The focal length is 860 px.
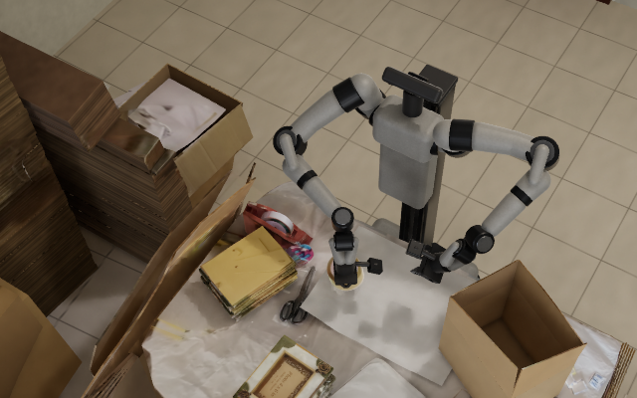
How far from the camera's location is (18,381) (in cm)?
280.7

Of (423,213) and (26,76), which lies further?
(423,213)

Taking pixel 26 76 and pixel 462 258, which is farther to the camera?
pixel 26 76

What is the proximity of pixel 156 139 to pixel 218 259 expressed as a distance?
41.7 centimetres

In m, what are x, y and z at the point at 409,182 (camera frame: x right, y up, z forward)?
(0.286, 0.052, 2.708)

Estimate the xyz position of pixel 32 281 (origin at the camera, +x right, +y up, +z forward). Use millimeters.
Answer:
(-1007, -289, 3039)

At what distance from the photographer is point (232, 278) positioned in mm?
2605

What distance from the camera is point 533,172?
2271mm

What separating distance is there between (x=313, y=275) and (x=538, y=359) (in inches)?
28.55

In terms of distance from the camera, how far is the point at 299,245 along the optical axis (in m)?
2.744

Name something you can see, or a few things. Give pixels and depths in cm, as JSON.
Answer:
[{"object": "plastic sheet", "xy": [264, 328], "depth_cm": 261.3}, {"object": "open brown cardboard box", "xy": [494, 346], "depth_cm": 220.7}]

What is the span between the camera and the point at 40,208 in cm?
287.5

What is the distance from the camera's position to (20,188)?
274.4 cm

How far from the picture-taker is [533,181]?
227.1 cm

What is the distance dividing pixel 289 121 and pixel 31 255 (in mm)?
1541

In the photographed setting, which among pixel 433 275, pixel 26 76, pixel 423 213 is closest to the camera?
pixel 433 275

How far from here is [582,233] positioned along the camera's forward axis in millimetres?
3707

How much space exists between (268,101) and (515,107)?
1.187 m
